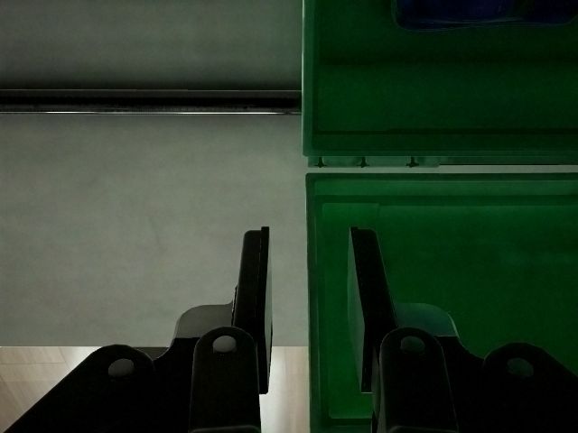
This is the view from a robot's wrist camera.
Tell me how far into the scene the point at (450,152) sits, measured from the camera.
About 16.3 cm
How far does the camera sit from the point at (85,333)?
About 30.5 cm
distance camera the point at (340,123)
About 17.2 cm
Distance from camera to the point at (107,385): does it exceed 4 cm? Write 1 for yes and 0 for no.
1
